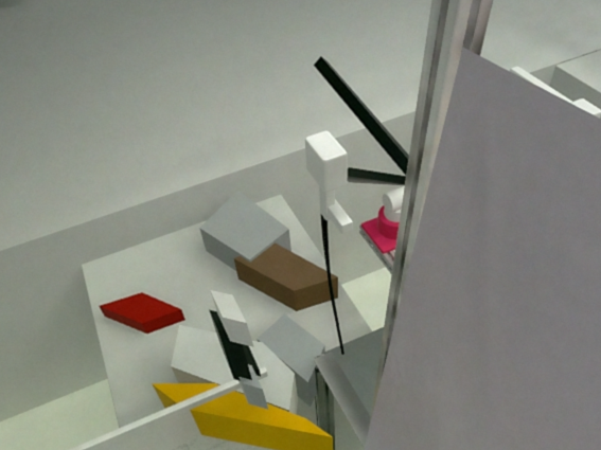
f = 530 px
If I'm looking through this camera, how far away is pixel [589, 182]?
(1) 47.2 cm (2) 27.7 cm
(2) 27.7 cm

the depth at pixel [567, 417]?
(1) 75.8 cm (2) 7.7 cm (3) 35.4 cm (4) 16.5 cm
(3) 35.4 cm

Let me know the depth of pixel [326, 399].
(1) 92.0 cm (2) 180.7 cm (3) 129.0 cm (4) 253.2 cm
(3) 129.0 cm

